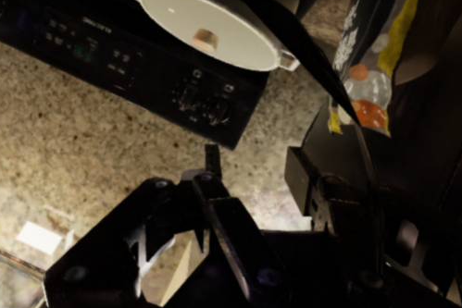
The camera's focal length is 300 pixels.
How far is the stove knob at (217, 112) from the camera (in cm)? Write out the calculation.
Actual size: about 5.0 cm
Endpoints: (210, 120), (227, 103)
Apparent size = sqrt((227 - 210)^2 + (120 - 103)^2) = 24 px
Depth = focal length * actual size / apparent size = 300 * 5.0 / 24 = 62.5 cm
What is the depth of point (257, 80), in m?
0.63
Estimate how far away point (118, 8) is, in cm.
65.1
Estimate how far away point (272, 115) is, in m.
0.75
